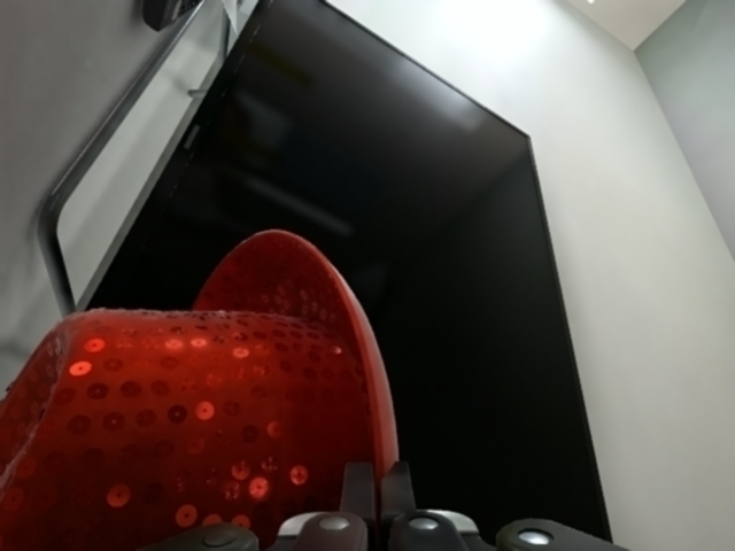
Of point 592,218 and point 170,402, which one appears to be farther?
point 592,218

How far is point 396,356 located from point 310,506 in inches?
15.09

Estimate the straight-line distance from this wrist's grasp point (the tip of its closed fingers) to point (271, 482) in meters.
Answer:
0.029

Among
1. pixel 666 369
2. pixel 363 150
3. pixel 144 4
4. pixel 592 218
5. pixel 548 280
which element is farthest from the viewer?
pixel 592 218

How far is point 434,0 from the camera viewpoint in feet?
5.661

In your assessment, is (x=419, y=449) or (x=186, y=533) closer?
(x=186, y=533)

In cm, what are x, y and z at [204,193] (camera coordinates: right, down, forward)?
(-16.4, -8.3, 49.3)

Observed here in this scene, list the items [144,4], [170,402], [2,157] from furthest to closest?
[144,4] → [2,157] → [170,402]

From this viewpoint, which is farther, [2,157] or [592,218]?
[592,218]

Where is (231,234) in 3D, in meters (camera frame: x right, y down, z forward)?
(-0.135, -0.040, 0.484)

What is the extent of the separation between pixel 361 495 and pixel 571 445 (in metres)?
0.563

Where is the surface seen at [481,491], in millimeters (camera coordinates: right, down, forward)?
(113, 214, 482)

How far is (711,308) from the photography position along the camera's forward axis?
5.108 feet

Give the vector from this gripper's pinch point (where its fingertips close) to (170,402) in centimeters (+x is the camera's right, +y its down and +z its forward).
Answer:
(-5.6, -2.6, 0.2)

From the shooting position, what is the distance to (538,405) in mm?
593

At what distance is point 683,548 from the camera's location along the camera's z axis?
36.64 inches

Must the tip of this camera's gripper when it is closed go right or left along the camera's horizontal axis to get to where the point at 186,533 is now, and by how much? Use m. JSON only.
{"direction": "left", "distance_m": 0.033}

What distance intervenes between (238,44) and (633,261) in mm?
1279

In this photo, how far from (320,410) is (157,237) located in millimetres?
345

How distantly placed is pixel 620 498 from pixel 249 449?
3.283 feet

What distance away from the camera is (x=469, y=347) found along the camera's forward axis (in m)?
0.583

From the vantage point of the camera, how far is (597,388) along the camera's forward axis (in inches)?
41.37

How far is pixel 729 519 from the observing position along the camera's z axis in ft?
3.433

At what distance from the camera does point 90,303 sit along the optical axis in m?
0.378

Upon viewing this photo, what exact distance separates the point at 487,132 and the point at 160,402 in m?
0.898

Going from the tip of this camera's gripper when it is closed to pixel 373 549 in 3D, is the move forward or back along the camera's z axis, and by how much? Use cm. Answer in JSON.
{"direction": "back", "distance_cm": 3.7}

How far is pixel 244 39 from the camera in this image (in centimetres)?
66.5
